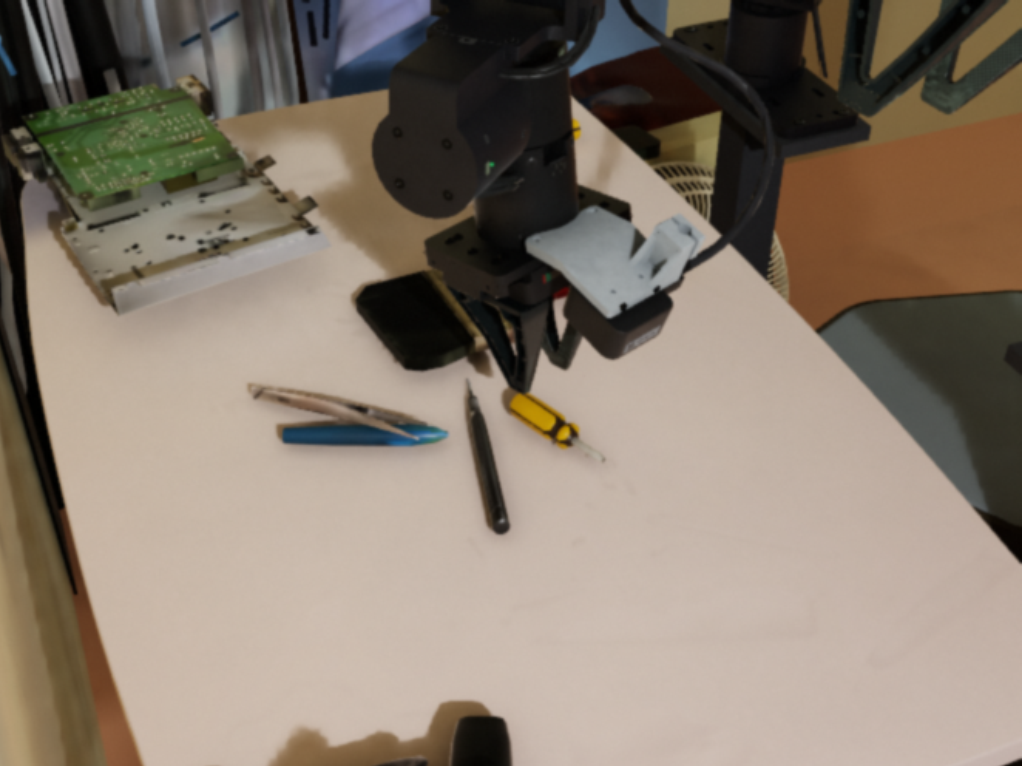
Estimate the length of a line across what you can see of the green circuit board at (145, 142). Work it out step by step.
Actual span: about 12.2 cm
Edge pixels: (55, 165), (214, 125)
Span in pixels = sqrt((214 - 55)^2 + (165 - 125)^2) = 164 px
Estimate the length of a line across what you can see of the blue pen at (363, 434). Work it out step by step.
Actual span: about 10.0 cm
Edge pixels: (282, 434), (449, 434)
Span in pixels = 449 - 282 = 167 px
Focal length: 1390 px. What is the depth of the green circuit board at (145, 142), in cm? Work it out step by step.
Distance from the camera = focal length * actual span / span in pixels = 1390 * 12.2 / 164 = 103.4 cm
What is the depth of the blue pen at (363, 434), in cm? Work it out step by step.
Distance from the camera = focal length * actual span / span in pixels = 1390 * 10.0 / 167 = 83.2 cm
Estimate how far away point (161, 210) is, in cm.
100.5
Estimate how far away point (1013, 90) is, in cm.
235.0
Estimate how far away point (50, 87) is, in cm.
133.8
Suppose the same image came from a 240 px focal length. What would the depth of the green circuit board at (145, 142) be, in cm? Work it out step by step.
Distance from the camera = focal length * actual span / span in pixels = 240 * 12.2 / 164 = 17.9 cm
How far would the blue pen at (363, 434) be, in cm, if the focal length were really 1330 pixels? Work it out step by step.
Distance from the camera = focal length * actual span / span in pixels = 1330 * 10.0 / 167 = 79.6 cm
